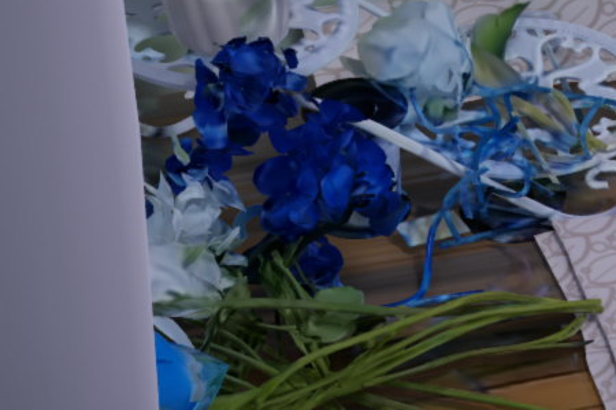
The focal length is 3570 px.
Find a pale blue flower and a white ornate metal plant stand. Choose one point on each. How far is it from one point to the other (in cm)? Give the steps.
Pale blue flower: at (411, 49), depth ≈ 282.5 cm
White ornate metal plant stand: at (529, 28), depth ≈ 296.0 cm
Difference across the image ≈ 9.5 cm
Depth difference = 296.0 − 282.5 = 13.5 cm
Straight-line distance = √(difference across the image² + depth difference²) = √(9.5² + 13.5²) = 16.5 cm
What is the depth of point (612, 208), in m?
2.839
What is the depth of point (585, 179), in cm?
281.7
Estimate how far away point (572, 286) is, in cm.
276.8
